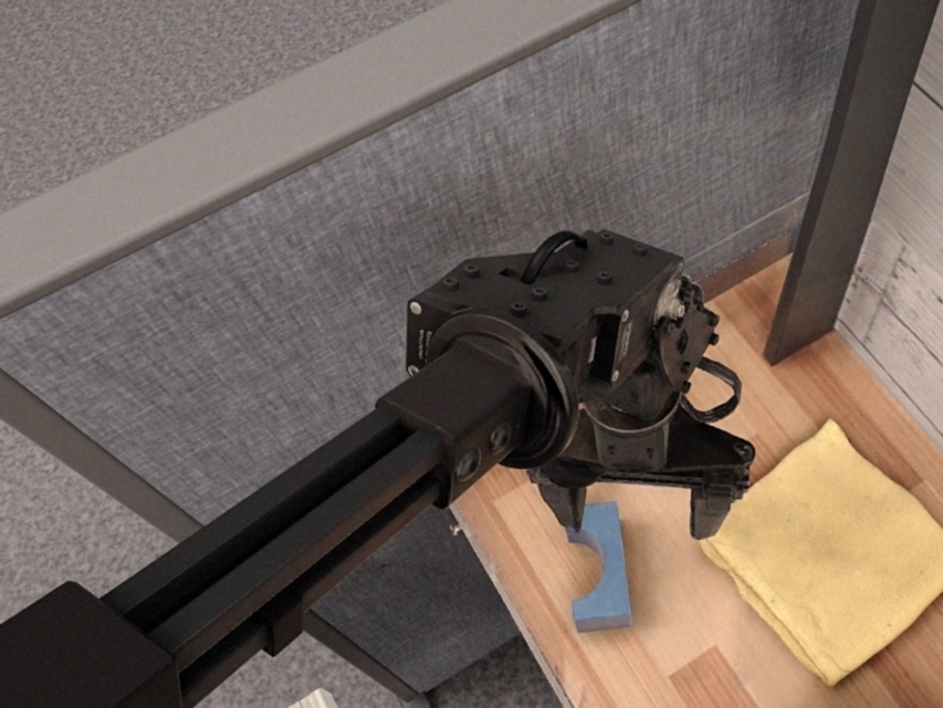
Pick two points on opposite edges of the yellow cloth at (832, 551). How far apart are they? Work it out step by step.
True size ≈ 10.6 cm
Opposite edges: (765, 476), (903, 630)
Size in pixels = sqrt((903 - 765)^2 + (630 - 476)^2) = 207 px
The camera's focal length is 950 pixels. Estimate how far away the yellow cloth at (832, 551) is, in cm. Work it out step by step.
Depth = focal length * true size / size in pixels = 950 * 10.6 / 207 = 48.6 cm
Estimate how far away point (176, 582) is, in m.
0.181
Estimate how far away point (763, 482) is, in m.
0.532
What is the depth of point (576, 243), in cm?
30.8
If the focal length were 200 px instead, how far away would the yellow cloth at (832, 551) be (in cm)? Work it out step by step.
Depth = focal length * true size / size in pixels = 200 * 10.6 / 207 = 10.2 cm
